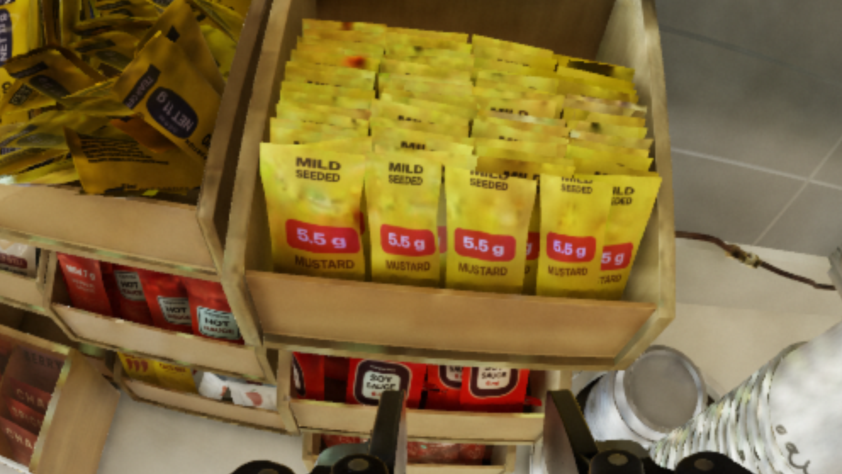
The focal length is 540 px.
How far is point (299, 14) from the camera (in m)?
0.216
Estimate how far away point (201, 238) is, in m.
0.205
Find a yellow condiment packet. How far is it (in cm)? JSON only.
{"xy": [168, 109], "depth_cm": 17.4}
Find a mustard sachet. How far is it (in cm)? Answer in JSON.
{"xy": [481, 228], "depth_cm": 19.2}
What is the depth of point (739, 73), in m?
0.349
